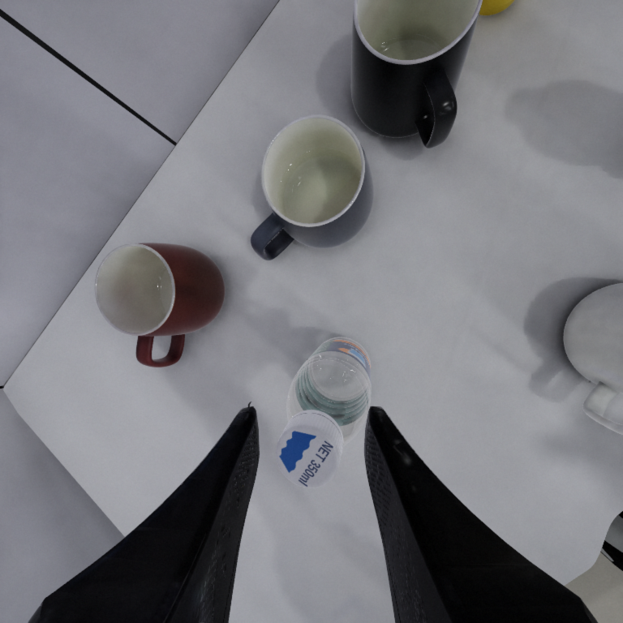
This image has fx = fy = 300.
Depth estimate for the spot at pixel [346, 594], please. [centimetres] Tell me briefly. Answer: 32.8 cm or so.
Tell which is farther away: the spot at pixel [274, 160] or the red cup at [153, 277]. Tell me briefly. Answer: The red cup at [153, 277].
I'd like the distance from the camera to the gray cup at [326, 204]. [centimetres] Tell me briefly. Answer: The camera is 27.4 cm from the gray cup at [326, 204].
Quick sanity check: the spot at pixel [172, 109] more than 40 cm out from the camera? Write 1 for yes and 0 for no. Answer: 0
Please tell me the depth of the spot at pixel [178, 134] as seen from the camera. [centimetres] Tell me briefly. Answer: Depth: 32.2 cm.
How far does the camera sit from the spot at pixel [268, 238]? [centimetres] Tell me briefly. Answer: Close to 24.2 cm.
Tell me the distance between the camera and the spot at pixel [345, 498]. [centimetres] Tell me briefly. Answer: The spot at pixel [345, 498] sits about 32.0 cm away.
